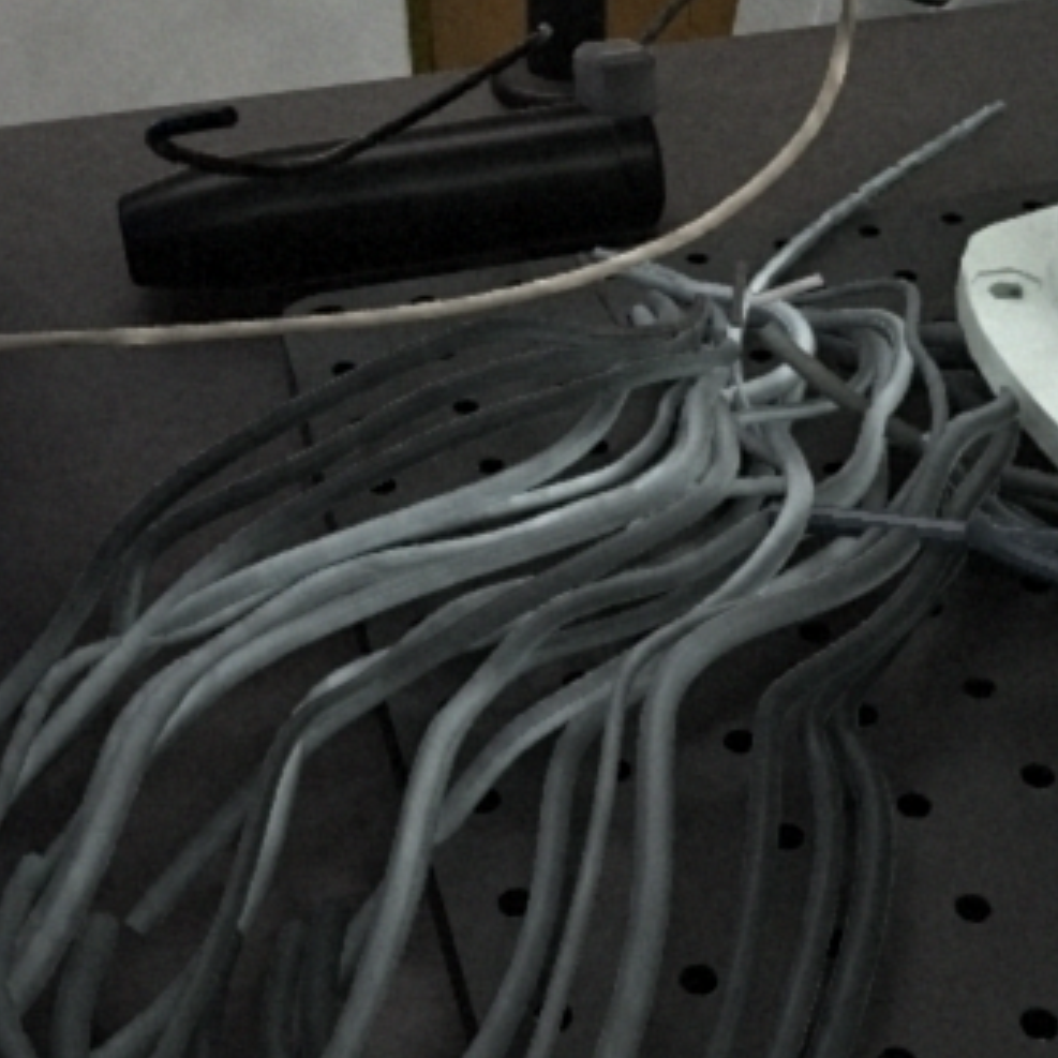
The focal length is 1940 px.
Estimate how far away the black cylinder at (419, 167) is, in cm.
53.0
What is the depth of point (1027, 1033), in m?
0.324
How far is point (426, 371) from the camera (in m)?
0.483
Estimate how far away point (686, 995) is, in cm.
32.4
